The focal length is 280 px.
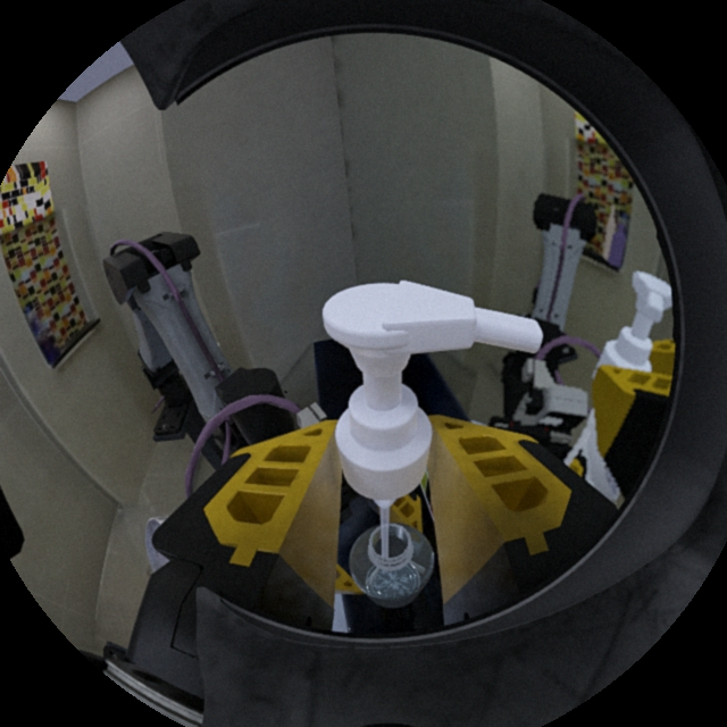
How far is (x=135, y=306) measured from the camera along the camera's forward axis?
262mm

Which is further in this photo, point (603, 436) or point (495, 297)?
point (495, 297)

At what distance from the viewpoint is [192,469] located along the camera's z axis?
181 mm

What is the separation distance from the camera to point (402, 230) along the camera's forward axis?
22.4 cm

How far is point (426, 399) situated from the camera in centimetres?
25.2

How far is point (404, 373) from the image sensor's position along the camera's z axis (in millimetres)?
320

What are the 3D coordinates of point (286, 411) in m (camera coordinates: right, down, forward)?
(-0.074, 0.046, 0.259)

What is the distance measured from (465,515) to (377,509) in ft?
0.730

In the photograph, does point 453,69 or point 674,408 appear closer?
point 674,408

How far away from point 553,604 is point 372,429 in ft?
0.199

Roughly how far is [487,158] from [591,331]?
82 mm

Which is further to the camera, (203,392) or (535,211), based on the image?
(203,392)

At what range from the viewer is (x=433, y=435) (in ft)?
0.271

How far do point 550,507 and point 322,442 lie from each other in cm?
5.9

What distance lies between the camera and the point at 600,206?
47 millimetres

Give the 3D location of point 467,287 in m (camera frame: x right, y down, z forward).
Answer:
(0.056, -0.041, 0.139)

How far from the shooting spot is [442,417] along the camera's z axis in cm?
8.8

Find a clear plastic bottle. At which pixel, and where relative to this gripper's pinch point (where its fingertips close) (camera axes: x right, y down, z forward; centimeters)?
(395,587), offset (1.5, 12.9, 4.8)
